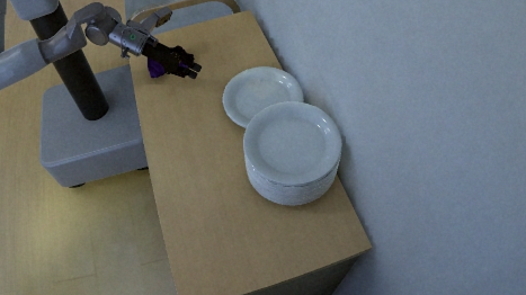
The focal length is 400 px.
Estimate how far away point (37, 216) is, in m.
1.68
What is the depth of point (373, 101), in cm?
62.0
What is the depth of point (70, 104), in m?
1.75
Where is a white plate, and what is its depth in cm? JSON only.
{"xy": [281, 152], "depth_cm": 79.4}
